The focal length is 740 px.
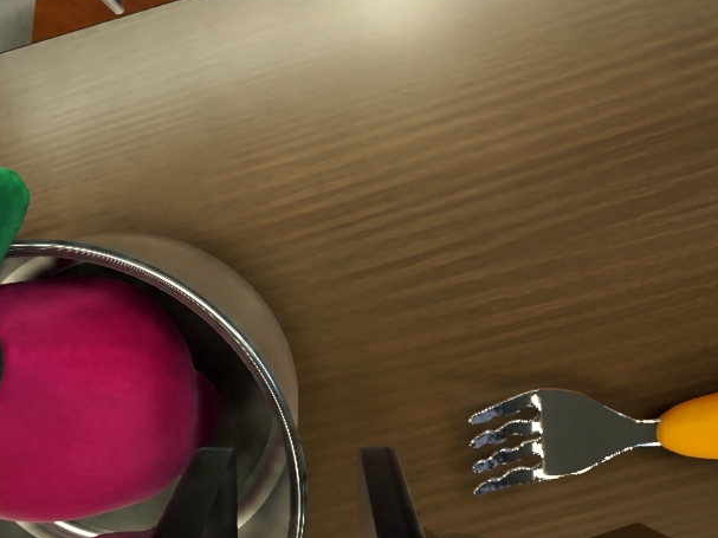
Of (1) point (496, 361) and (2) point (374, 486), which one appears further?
(1) point (496, 361)

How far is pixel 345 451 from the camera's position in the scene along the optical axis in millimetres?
204

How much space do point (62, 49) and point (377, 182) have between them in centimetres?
8.9

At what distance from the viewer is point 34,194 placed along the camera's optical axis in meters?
0.191

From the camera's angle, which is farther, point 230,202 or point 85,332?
point 230,202

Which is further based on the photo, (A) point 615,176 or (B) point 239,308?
(A) point 615,176

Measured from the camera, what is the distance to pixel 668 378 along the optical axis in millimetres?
208

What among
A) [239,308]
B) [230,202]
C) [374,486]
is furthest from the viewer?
[230,202]

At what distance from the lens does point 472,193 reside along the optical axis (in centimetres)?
19.8

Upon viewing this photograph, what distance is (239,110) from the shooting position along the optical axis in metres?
0.192

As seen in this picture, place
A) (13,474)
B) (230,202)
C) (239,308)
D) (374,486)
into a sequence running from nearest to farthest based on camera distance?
(374,486) → (13,474) → (239,308) → (230,202)

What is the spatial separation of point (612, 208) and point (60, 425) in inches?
5.73

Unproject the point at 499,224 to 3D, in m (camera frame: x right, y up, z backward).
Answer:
(0.037, 0.012, -0.200)

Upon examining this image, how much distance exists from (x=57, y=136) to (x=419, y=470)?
13.2 centimetres

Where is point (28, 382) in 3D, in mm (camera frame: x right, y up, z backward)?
(-60, -21, -133)

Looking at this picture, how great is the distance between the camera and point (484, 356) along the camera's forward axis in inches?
8.02

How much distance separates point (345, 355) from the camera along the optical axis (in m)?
0.201

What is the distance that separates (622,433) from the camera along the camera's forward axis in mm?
201

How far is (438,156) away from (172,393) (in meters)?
0.093

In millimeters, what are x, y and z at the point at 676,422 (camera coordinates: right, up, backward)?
(81, -39, -197)

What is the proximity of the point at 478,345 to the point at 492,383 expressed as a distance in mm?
11

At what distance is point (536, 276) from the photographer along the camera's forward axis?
202 mm

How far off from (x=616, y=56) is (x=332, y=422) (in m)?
0.122
